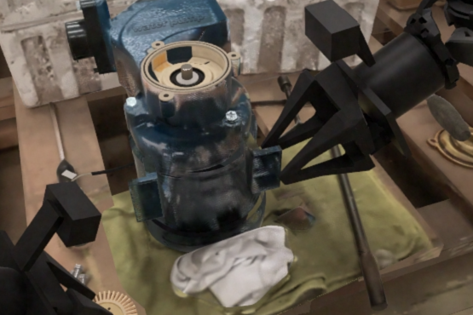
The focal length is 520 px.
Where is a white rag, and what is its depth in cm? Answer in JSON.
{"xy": [253, 275], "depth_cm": 47.4}
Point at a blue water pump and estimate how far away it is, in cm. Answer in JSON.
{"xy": [175, 197], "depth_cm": 46.6}
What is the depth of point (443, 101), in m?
0.643
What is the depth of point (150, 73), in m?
0.458
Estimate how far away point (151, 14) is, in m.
0.515
